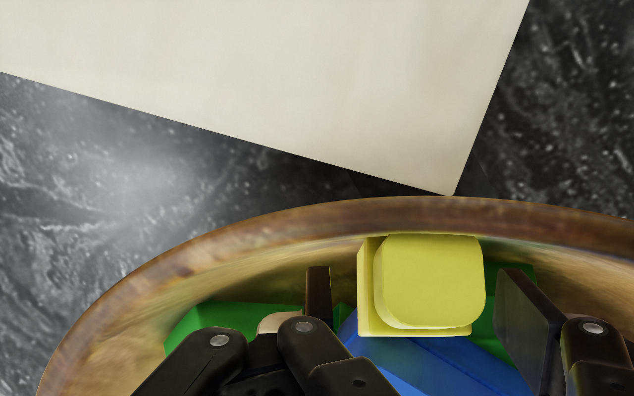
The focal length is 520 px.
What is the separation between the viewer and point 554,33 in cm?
19.2

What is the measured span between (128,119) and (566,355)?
0.204 meters

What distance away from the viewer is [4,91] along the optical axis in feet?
0.816

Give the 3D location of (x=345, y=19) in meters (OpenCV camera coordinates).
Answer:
(0.008, -0.050, 0.146)

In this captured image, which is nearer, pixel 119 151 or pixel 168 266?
pixel 168 266

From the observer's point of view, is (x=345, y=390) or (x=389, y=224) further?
(x=389, y=224)

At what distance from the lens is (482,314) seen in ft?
0.685

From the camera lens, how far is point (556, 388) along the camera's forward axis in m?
0.125

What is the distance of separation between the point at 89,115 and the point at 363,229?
166 mm

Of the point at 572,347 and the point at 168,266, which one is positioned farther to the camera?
the point at 168,266

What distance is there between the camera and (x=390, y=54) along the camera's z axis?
0.148m

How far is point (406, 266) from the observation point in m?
0.144

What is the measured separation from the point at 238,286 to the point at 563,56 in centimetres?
15.4

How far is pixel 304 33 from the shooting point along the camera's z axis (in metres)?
0.150

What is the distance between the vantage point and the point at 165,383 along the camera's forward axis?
0.098m

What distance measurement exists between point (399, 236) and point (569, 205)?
4.35 inches

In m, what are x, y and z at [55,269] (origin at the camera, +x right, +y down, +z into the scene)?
(-0.146, 0.040, 0.293)
